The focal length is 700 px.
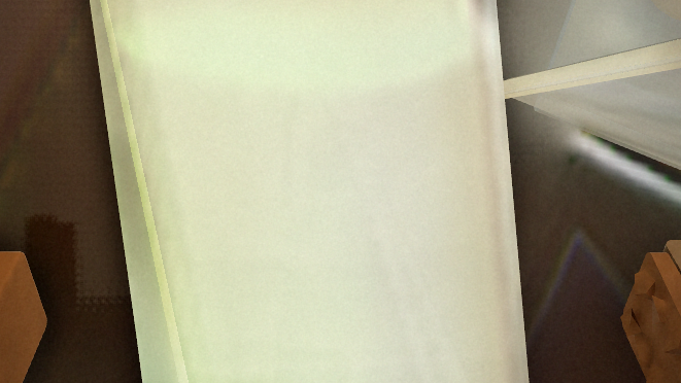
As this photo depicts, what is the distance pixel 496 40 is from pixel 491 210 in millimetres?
21

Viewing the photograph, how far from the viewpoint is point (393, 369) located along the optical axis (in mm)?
85

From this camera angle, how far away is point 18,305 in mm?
78

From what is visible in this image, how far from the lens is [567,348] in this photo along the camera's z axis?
0.365 feet

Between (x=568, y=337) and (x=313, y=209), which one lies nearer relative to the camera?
(x=313, y=209)

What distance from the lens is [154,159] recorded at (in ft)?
0.260

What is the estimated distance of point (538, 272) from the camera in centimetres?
11.0

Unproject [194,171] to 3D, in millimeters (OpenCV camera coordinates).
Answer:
(-17, -2, 79)

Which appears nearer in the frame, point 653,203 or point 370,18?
point 370,18

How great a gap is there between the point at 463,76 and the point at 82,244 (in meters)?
0.056

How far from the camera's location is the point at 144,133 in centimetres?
7.9

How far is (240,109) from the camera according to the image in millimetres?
80

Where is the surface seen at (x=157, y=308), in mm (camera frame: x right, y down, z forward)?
(-23, 15, 88)

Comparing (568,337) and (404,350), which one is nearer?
(404,350)

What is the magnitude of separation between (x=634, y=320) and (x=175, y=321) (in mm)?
54

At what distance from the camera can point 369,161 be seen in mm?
83

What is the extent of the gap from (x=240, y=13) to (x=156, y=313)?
3.9cm

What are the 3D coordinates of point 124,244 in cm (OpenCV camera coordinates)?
(-2.9, 0.7, 9.3)

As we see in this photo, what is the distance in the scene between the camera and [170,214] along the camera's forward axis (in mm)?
80

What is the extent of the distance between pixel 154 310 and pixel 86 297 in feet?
0.045
